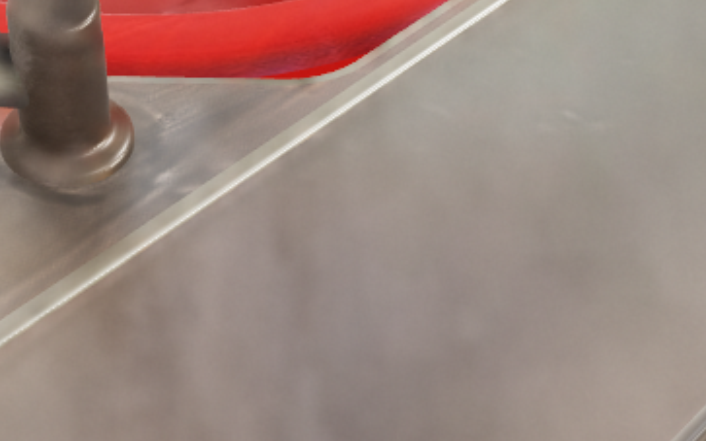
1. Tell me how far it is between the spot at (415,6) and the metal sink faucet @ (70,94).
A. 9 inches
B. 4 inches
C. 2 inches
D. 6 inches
D
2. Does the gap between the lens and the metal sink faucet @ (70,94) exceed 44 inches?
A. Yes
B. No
B
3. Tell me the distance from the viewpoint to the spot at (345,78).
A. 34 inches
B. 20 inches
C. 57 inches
B
